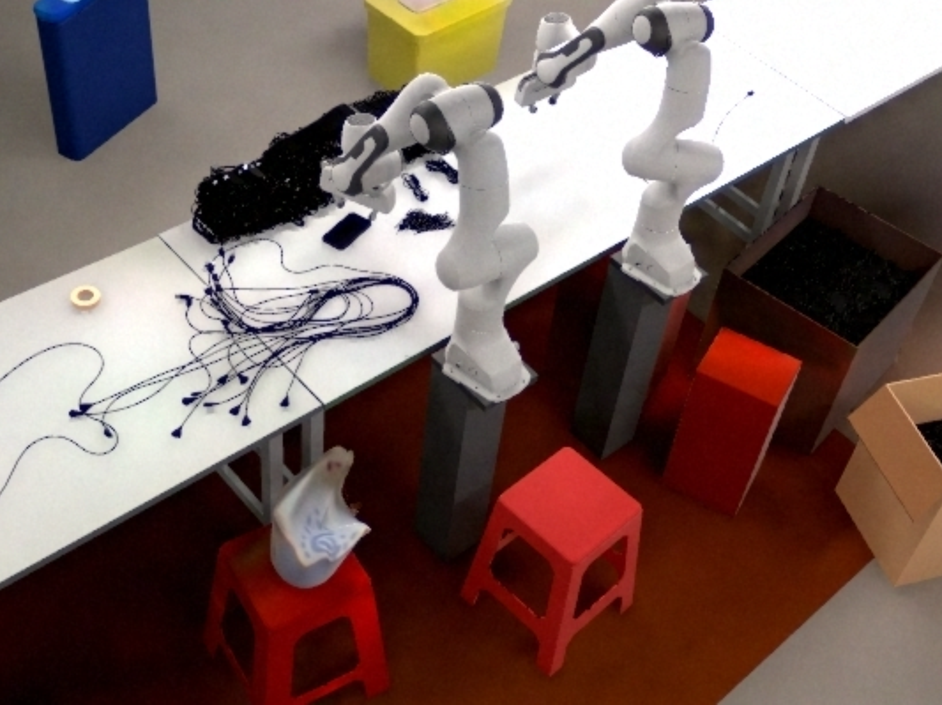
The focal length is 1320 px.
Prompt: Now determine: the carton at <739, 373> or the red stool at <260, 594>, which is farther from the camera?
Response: carton

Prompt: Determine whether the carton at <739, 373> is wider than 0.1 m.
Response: yep

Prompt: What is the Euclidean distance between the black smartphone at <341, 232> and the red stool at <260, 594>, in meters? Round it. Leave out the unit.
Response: 1.0

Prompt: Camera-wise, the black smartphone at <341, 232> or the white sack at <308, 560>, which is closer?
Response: white sack

